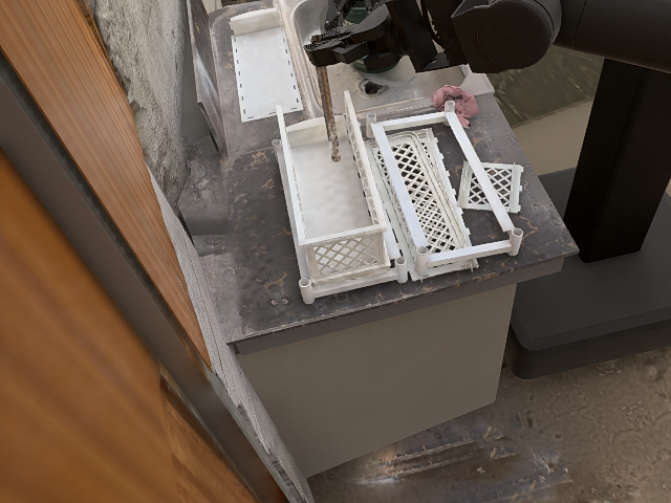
greater camera distance (the white lattice panel near 437,195, the point at 325,60) - The white lattice panel near 437,195.
greater camera distance (the point at 395,189, the point at 115,170) - The point at 395,189.
greater camera distance (the point at 630,239, the point at 160,147) - The point at 630,239.
greater camera distance (the point at 513,24, the point at 622,381) - The point at 622,381.
point-to-point distance the point at 622,381–the white lattice panel near 437,195 - 90.4 cm.
